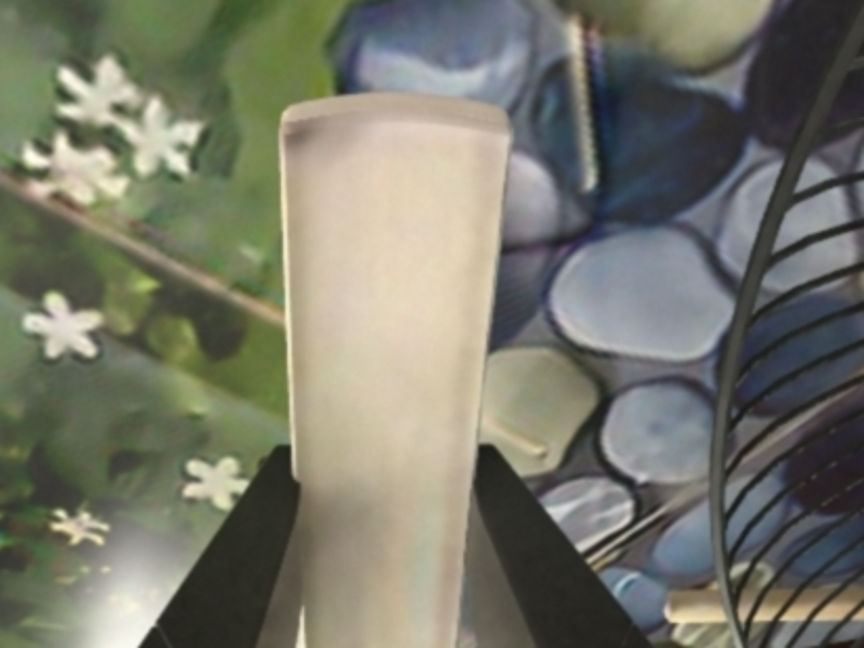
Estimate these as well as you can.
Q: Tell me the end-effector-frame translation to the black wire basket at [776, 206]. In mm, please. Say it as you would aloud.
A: Right: sixty-five millimetres, up: twenty-five millimetres, forward: thirty-two millimetres.
